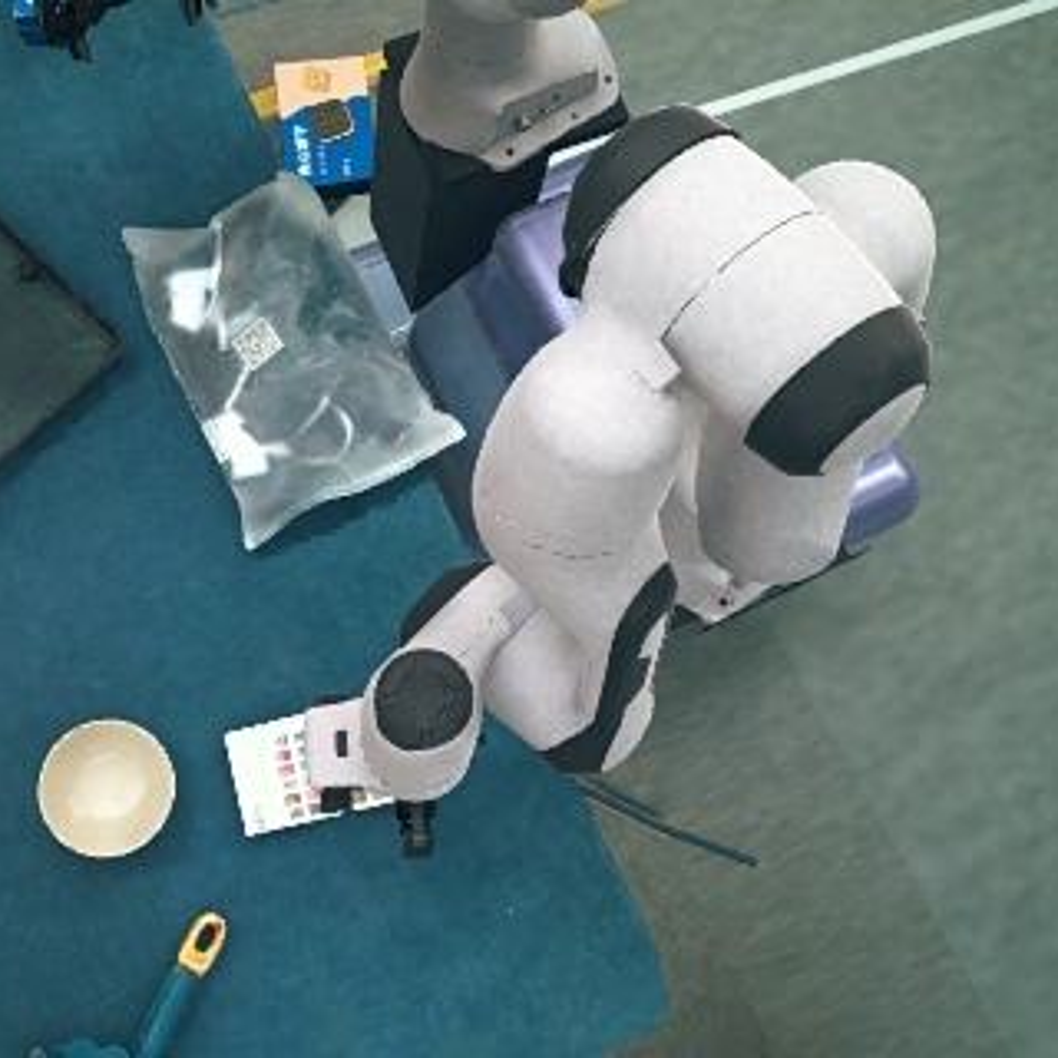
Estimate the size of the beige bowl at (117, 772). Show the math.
Real size ≈ 11.9 cm
Edge pixels: (107, 720), (107, 856)
Size in the image = 856 - 720 = 136 px
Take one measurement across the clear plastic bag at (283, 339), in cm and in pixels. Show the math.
Real size ≈ 19.9 cm
Edge pixels: (185, 390), (370, 295)
Size in the image = √((370 - 185)² + (390 - 295)²) = 208 px
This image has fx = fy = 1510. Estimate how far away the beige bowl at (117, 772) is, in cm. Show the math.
Distance = focal length · real size / size in the image = 1510 · 11.9 / 136 = 132.1 cm
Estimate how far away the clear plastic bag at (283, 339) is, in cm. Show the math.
Distance = focal length · real size / size in the image = 1510 · 19.9 / 208 = 144.5 cm
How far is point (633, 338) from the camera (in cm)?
79.5
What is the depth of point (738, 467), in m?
1.030
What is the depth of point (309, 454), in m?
1.418
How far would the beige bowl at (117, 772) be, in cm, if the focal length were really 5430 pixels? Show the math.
Distance = focal length · real size / size in the image = 5430 · 11.9 / 136 = 475.1 cm
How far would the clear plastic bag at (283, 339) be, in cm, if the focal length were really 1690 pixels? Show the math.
Distance = focal length · real size / size in the image = 1690 · 19.9 / 208 = 161.7 cm
